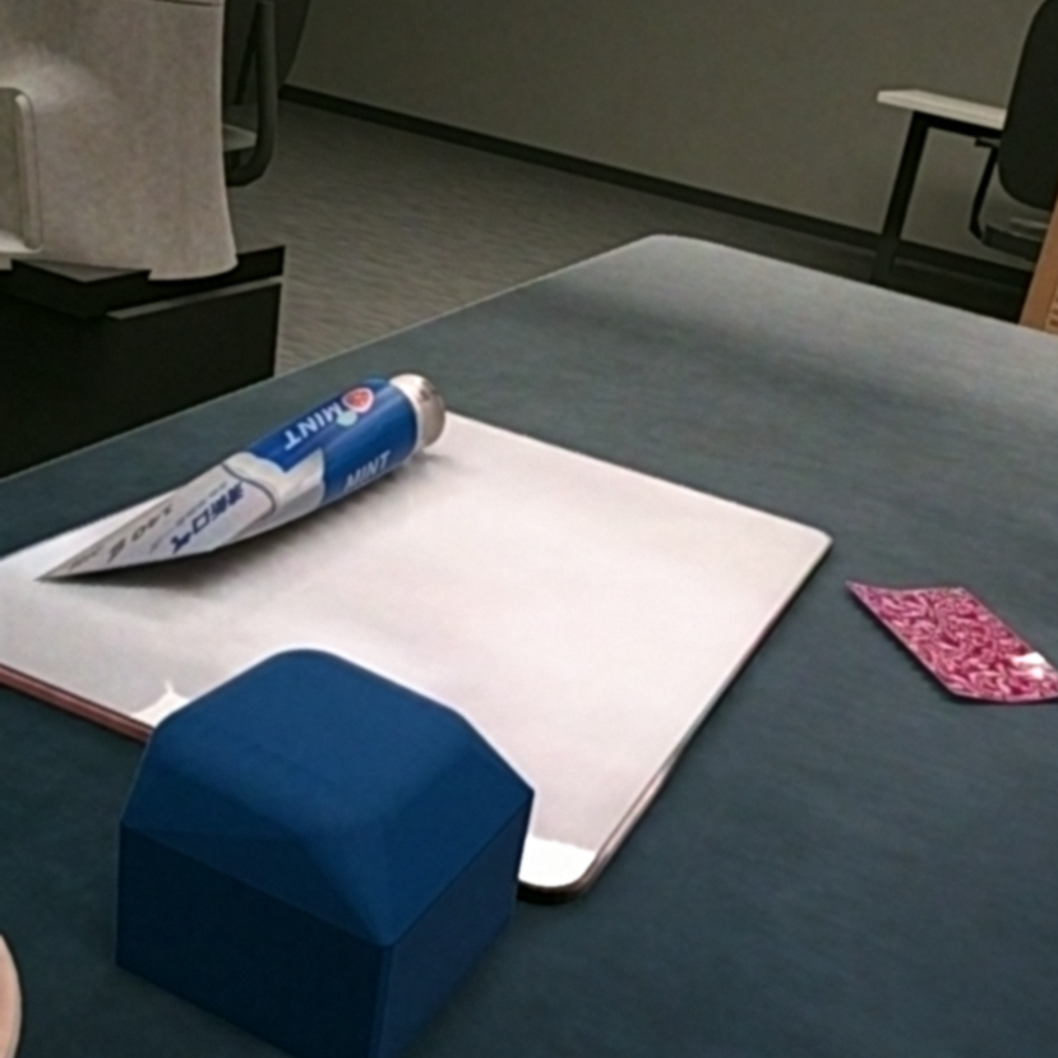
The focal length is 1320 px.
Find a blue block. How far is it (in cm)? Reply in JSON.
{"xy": [350, 864], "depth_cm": 24.5}
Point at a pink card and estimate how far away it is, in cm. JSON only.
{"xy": [953, 645], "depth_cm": 50.5}
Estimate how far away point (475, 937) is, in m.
0.291
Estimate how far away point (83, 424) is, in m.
0.711
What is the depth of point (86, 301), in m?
0.666
